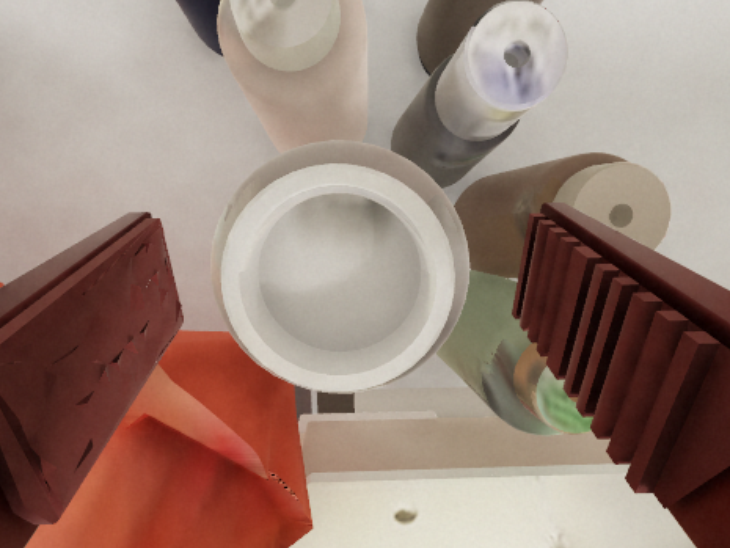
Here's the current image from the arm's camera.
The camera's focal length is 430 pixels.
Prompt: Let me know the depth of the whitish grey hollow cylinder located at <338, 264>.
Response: 9.5 cm

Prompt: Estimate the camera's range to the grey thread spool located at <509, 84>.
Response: 12.2 cm

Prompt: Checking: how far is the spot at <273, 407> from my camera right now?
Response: 13.8 cm

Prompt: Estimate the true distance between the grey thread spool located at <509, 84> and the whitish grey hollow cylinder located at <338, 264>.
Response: 7.2 cm

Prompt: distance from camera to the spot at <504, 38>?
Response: 12.1 cm

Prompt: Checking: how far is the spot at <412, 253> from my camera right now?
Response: 9.6 cm

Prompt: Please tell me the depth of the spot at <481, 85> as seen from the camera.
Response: 12.2 cm

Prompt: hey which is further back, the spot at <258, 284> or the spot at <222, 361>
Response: the spot at <222, 361>

